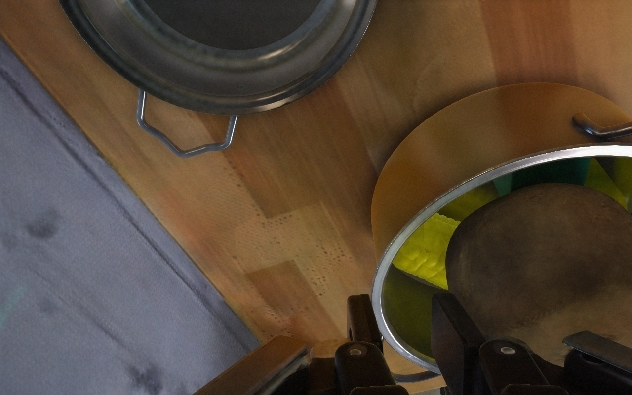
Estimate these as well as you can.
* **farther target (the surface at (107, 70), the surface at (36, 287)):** The surface at (107, 70).
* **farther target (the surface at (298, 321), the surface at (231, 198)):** The surface at (298, 321).
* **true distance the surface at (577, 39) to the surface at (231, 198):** 0.164 m.
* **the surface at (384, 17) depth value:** 0.184 m.
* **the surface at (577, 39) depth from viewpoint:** 0.190 m.
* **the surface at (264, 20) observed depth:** 0.184 m.
